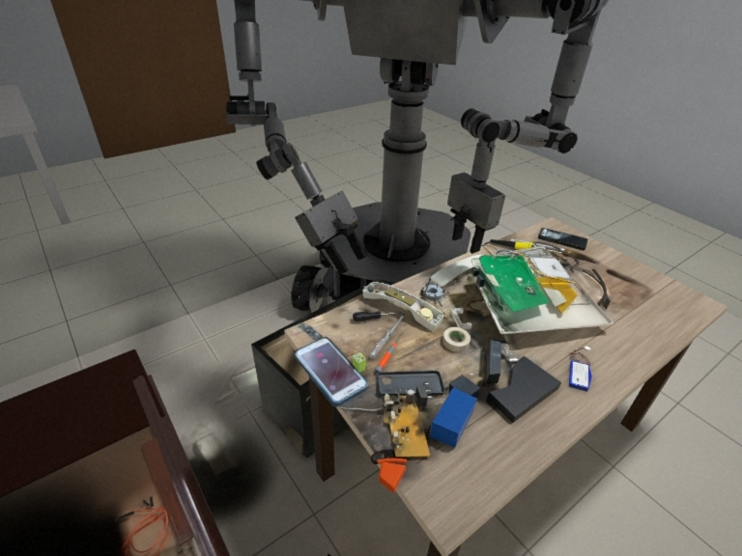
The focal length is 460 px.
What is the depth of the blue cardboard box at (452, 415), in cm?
86.9
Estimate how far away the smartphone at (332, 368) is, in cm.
101.0
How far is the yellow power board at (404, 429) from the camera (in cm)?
87.6
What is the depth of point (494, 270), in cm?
108.2
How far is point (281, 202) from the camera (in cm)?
261.1
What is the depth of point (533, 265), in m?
1.151
